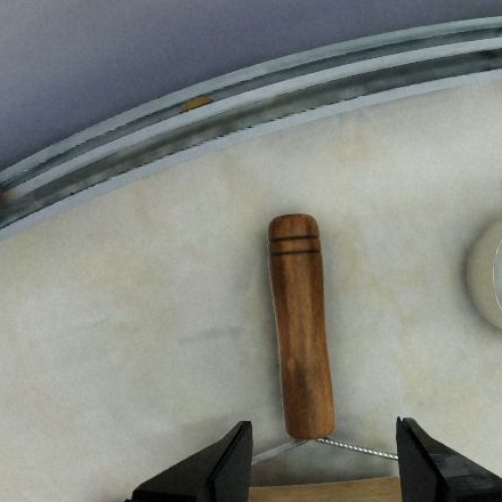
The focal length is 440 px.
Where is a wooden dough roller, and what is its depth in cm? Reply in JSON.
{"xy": [315, 402], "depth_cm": 21.6}
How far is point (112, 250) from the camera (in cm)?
24.0
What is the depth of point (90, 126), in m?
0.288
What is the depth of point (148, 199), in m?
0.238
